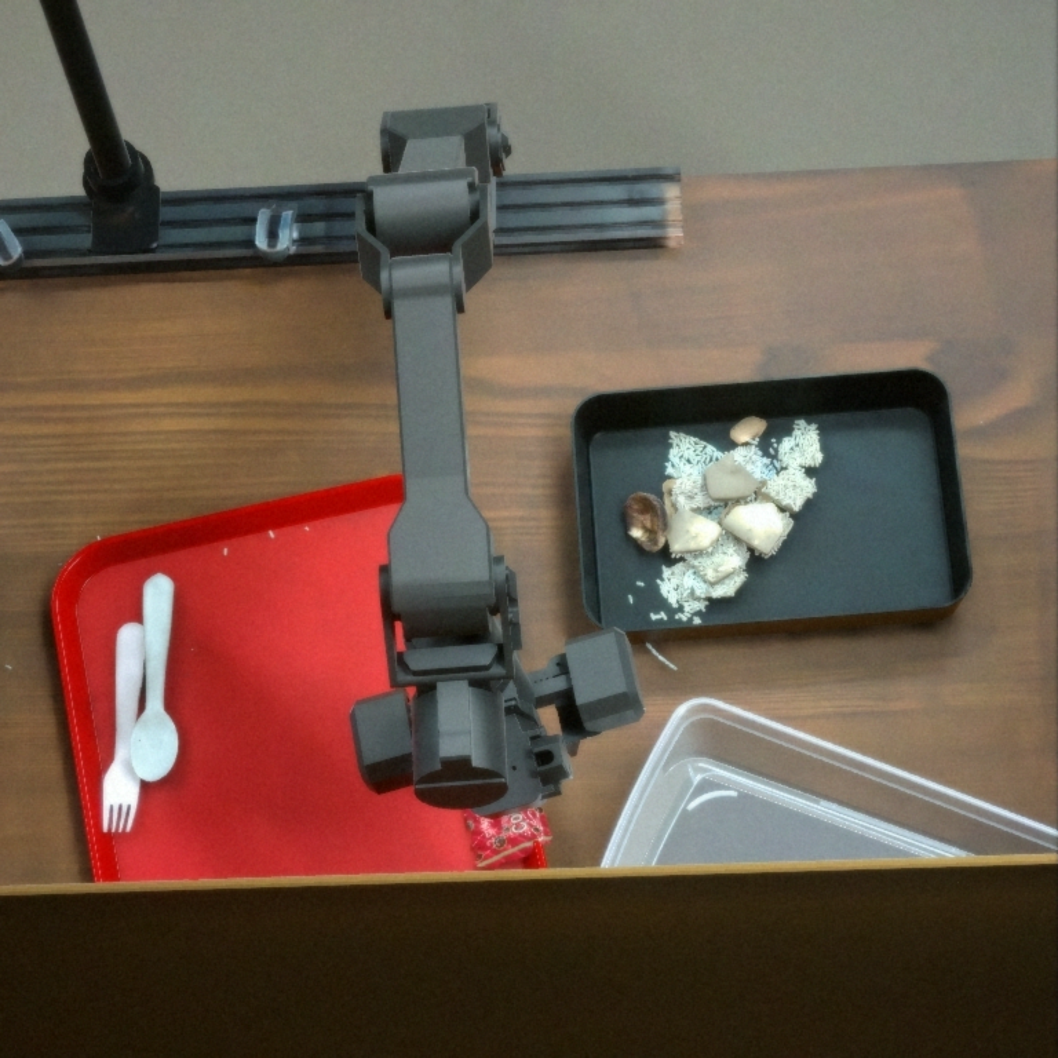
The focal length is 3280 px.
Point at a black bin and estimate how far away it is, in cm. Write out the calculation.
Location: (856, 537)
Edges: (577, 520), (962, 491)
Span in pixels = √((962 - 577)² + (520 - 491)²) = 386 px
True span ≈ 27.2 cm
Depth = focal length × true span / span in pixels = 3280 × 27.2 / 386 = 231.1 cm
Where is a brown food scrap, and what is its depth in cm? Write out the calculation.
Location: (645, 522)
Edges: (645, 493), (645, 549)
Span in pixels = 549 - 493 = 56 px
True span ≈ 4.1 cm
Depth = focal length × true span / span in pixels = 3280 × 4.1 / 56 = 240.1 cm
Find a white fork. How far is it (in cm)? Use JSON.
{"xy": [127, 695], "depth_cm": 229.6}
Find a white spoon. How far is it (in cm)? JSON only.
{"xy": [160, 758], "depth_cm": 227.9}
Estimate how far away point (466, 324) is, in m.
2.415
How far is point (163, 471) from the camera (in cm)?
238.1
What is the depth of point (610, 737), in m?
2.271
